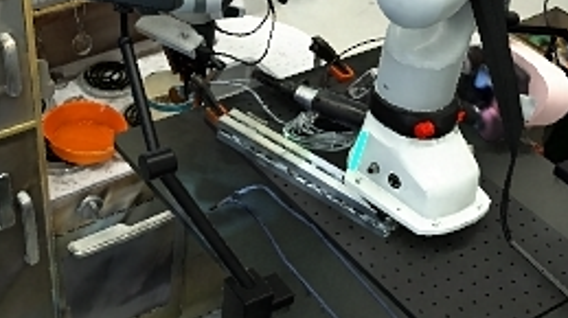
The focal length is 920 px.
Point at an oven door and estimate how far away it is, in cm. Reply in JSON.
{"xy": [132, 266], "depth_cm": 193.4}
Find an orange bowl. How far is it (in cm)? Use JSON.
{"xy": [91, 143], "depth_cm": 176.6}
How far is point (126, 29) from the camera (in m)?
1.162
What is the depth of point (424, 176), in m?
1.261
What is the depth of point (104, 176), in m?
1.729
